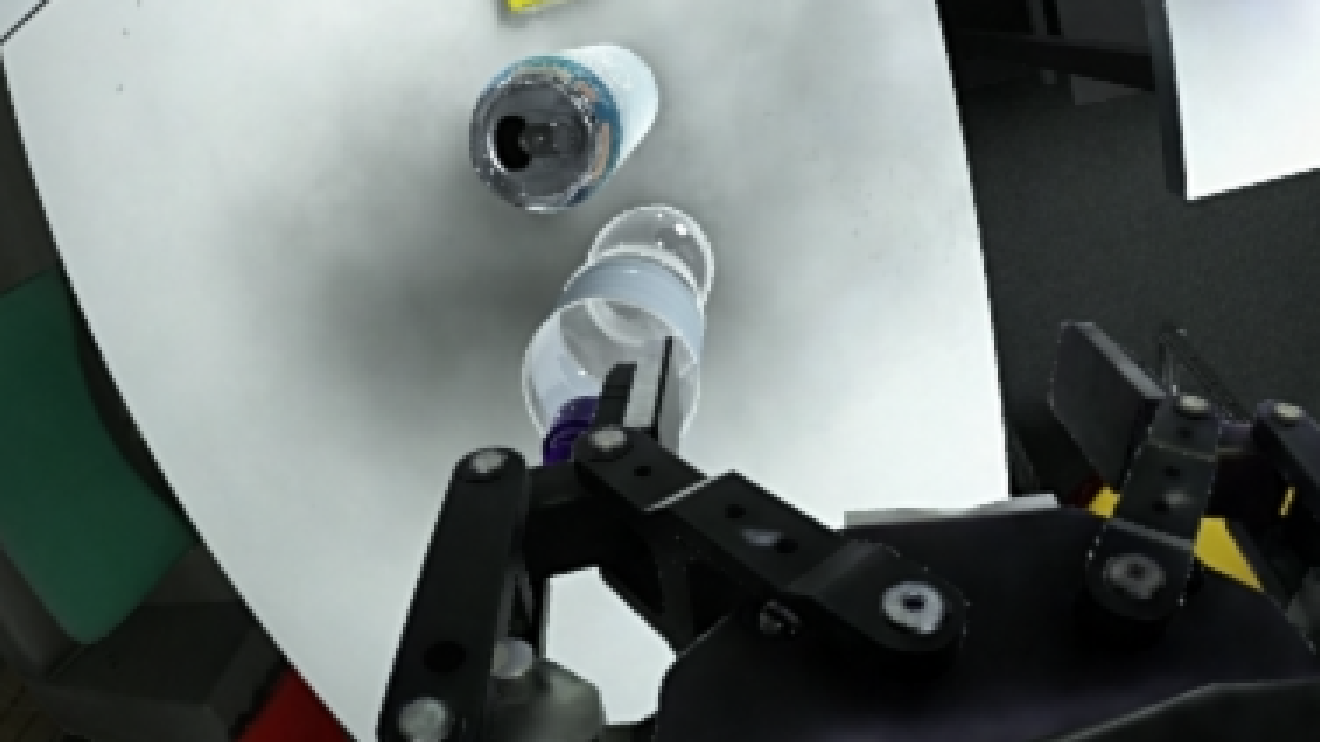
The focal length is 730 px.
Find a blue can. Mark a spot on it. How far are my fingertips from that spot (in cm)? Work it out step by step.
Where the fingertips would meet: pixel (865, 344), depth ≈ 16.9 cm
Blue can: pixel (537, 117), depth ≈ 27.4 cm
Forward = object depth − fingertip depth = 27.4 − 16.9 = 10.5 cm
Right of the fingertips ≈ -11.0 cm
Down from the fingertips ≈ -7.9 cm
Straight-line distance = √(forward² + right² + down²) = √(10.5² + (-11.0)² + (-7.9)²) = 17.1 cm
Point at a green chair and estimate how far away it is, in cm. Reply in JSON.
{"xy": [85, 551], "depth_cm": 66.6}
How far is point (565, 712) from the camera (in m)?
0.069
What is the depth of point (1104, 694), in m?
0.061
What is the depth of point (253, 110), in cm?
42.3
